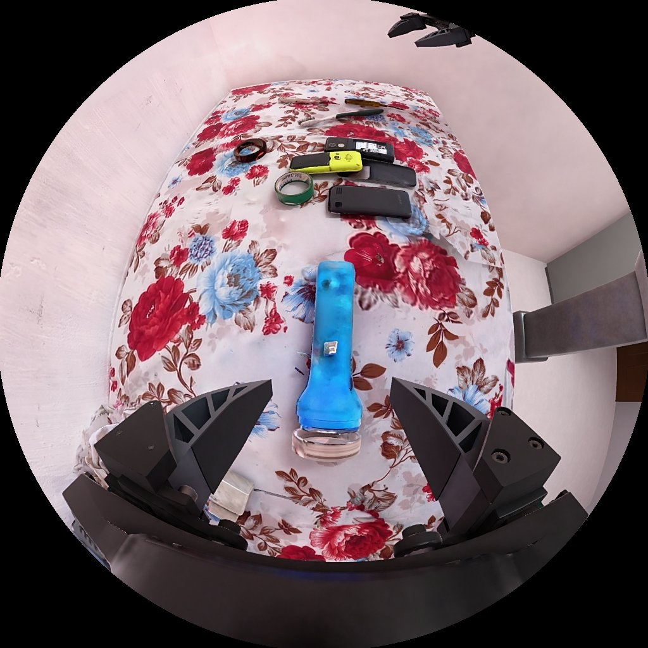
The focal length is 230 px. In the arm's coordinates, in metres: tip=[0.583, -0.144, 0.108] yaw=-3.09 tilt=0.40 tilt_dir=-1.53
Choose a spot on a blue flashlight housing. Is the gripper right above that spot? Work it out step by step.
Blue flashlight housing: pixel (334, 399)
Spot straight below the gripper: (330, 381)
Error right in the image ≈ 0.003 m
Error up in the image ≈ -0.015 m
Image right, in the arm's axes = (cos(yaw), sin(yaw)) = (cos(-3.09), sin(-3.09)) = (-0.999, -0.052)
Image up, in the arm's axes = (-sin(yaw), cos(yaw)) = (0.052, -0.999)
Move = error right × image right + error up × image up = 0.003 × (-0.999, -0.052) + (-0.015) × (0.052, -0.999) = (-0.004, 0.015) m
Target = tip + move = (0.583, -0.144) + (-0.004, 0.015) = (0.579, -0.129) m
Length of the move = √((-0.004)² + 0.015²) = 0.016 m
Lined up (within 0.02 m)? 0.016 < 0.02, so yes
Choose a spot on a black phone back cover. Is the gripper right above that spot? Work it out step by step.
Black phone back cover: pixel (362, 195)
Spot straight below the gripper: (330, 381)
Error right in the image ≈ 0.038 m
Error up in the image ≈ 0.221 m
Image right, in the arm's axes = (cos(yaw), sin(yaw)) = (cos(-3.09), sin(-3.09)) = (-0.999, -0.052)
Image up, in the arm's axes = (-sin(yaw), cos(yaw)) = (0.052, -0.999)
Move = error right × image right + error up × image up = 0.038 × (-0.999, -0.052) + 0.221 × (0.052, -0.999) = (-0.026, -0.223) m
Target = tip + move = (0.583, -0.144) + (-0.026, -0.223) = (0.557, -0.367) m
Length of the move = √((-0.026)² + (-0.223)²) = 0.225 m
Lined up (within 0.02 m)? 0.225 ≥ 0.02, so no
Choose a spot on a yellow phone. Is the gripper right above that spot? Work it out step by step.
Yellow phone: pixel (297, 164)
Spot straight below the gripper: (330, 381)
Error right in the image ≈ -0.050 m
Error up in the image ≈ 0.282 m
Image right, in the arm's axes = (cos(yaw), sin(yaw)) = (cos(-3.09), sin(-3.09)) = (-0.999, -0.052)
Image up, in the arm's axes = (-sin(yaw), cos(yaw)) = (0.052, -0.999)
Move = error right × image right + error up × image up = -0.050 × (-0.999, -0.052) + 0.282 × (0.052, -0.999) = (0.065, -0.279) m
Target = tip + move = (0.583, -0.144) + (0.065, -0.279) = (0.648, -0.423) m
Length of the move = √(0.065² + (-0.279)²) = 0.286 m
Lined up (within 0.02 m)? 0.286 ≥ 0.02, so no
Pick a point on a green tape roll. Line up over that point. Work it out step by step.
Green tape roll: pixel (292, 198)
Spot straight below the gripper: (330, 381)
Error right in the image ≈ -0.049 m
Error up in the image ≈ 0.212 m
Image right, in the arm's axes = (cos(yaw), sin(yaw)) = (cos(-3.09), sin(-3.09)) = (-0.999, -0.052)
Image up, in the arm's axes = (-sin(yaw), cos(yaw)) = (0.052, -0.999)
Move = error right × image right + error up × image up = -0.049 × (-0.999, -0.052) + 0.212 × (0.052, -0.999) = (0.060, -0.209) m
Target = tip + move = (0.583, -0.144) + (0.060, -0.209) = (0.643, -0.353) m
Length of the move = √(0.060² + (-0.209)²) = 0.217 m
Lined up already (within 0.02 m)? 0.217 ≥ 0.02, so no
